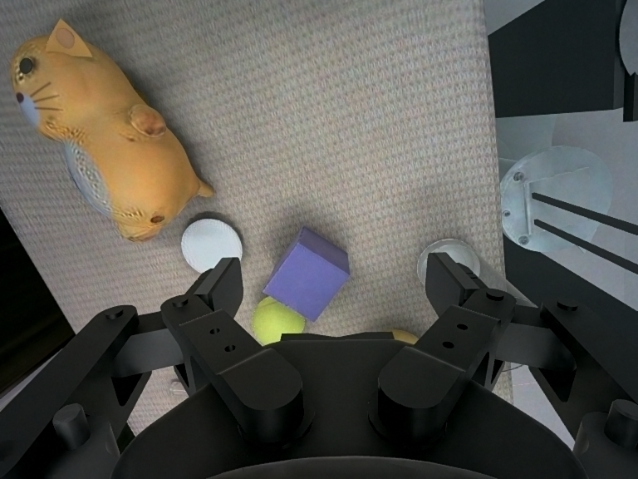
Q1. Of the purple cube at (x=311, y=264) and the spot at (x=626, y=322), which one is farther from the camera?
A1. the spot at (x=626, y=322)

Q2. Does the spot at (x=340, y=381) appear deeper in the image than the orange plush toy at (x=91, y=122)?
A2. no

Q3. Of the spot at (x=358, y=400) and the spot at (x=50, y=119), which has the smaller depth?
A3. the spot at (x=358, y=400)

Q4. Give me the depth of the spot at (x=161, y=433). I need it in cm.
A4. 6.2 centimetres

